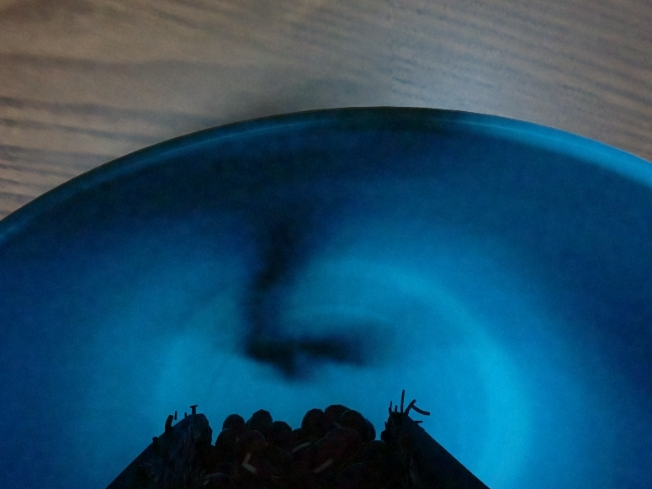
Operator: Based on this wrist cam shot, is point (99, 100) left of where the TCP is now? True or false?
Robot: True
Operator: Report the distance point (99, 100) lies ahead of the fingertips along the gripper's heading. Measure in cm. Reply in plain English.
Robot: The forward distance from the fingertips along the gripper's pointing direction to point (99, 100) is 8.1 cm.
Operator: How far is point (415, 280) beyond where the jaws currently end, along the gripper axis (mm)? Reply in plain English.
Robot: Point (415, 280) lies ahead of the gripper tips, along the gripper axis, by 28 mm.
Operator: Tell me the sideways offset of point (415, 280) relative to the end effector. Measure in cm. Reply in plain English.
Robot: The TCP must translate sideways to align with point (415, 280), by 3.5 cm right.
